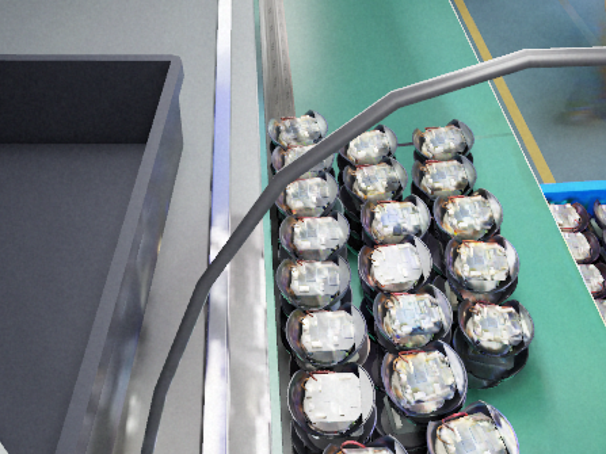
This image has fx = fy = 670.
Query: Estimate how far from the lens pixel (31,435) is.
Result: The camera is 52.2 centimetres from pixel (31,435).
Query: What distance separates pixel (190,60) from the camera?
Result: I'd estimate 86.9 centimetres.
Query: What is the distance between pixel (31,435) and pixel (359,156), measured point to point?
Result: My estimate is 51.1 centimetres.
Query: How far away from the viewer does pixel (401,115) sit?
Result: 113.3 centimetres, roughly.
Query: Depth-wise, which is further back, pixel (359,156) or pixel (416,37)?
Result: Pixel (416,37).
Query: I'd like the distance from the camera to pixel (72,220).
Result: About 67.2 centimetres from the camera.
